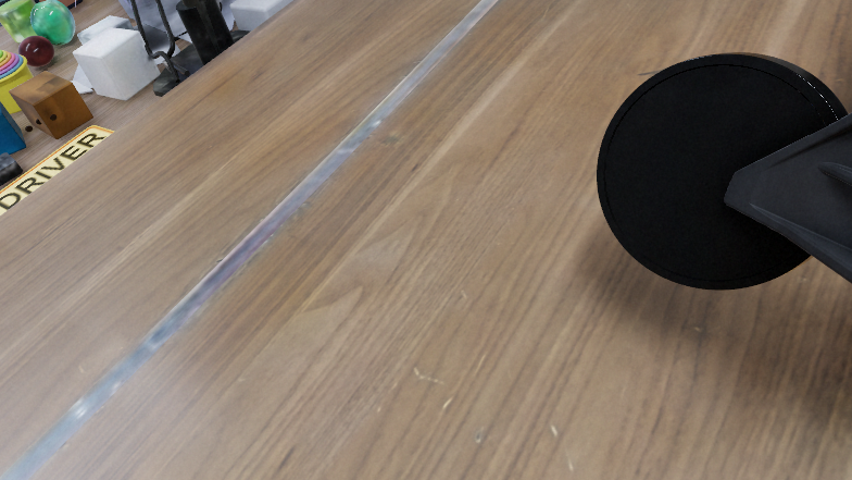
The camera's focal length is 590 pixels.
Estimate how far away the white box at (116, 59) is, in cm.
78.7
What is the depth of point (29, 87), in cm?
75.3
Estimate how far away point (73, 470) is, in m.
0.334
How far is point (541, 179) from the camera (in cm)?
40.8
